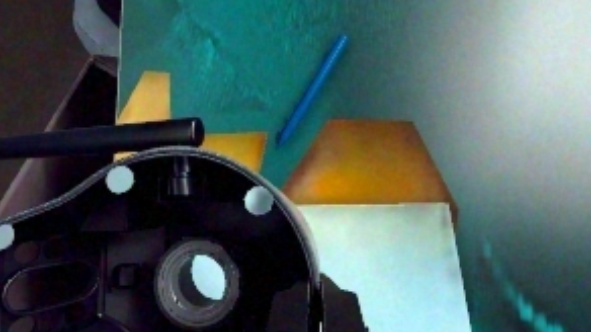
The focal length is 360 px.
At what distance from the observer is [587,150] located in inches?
10.44

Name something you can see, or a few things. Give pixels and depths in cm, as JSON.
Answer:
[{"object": "blue pen", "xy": [298, 118], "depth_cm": 29.1}]

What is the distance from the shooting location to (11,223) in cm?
16.2

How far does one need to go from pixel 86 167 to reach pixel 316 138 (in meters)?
0.466

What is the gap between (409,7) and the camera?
0.960 ft

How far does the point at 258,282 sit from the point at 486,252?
7.21 inches

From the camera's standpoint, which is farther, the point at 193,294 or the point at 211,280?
the point at 211,280

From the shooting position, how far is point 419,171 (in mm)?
282

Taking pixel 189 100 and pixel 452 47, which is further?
pixel 189 100

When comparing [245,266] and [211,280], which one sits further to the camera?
[211,280]

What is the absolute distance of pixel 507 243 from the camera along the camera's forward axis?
10.61 inches

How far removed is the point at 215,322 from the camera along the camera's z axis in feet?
0.582

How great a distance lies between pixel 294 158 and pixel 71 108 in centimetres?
37.8

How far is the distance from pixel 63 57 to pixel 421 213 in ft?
4.218

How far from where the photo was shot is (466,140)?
0.279m

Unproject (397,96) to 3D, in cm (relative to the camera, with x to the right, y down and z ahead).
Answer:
(8.5, -5.7, 28.9)

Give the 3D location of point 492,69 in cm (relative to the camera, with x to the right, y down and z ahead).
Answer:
(15.9, -7.7, 27.9)

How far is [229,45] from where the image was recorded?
31.3 centimetres
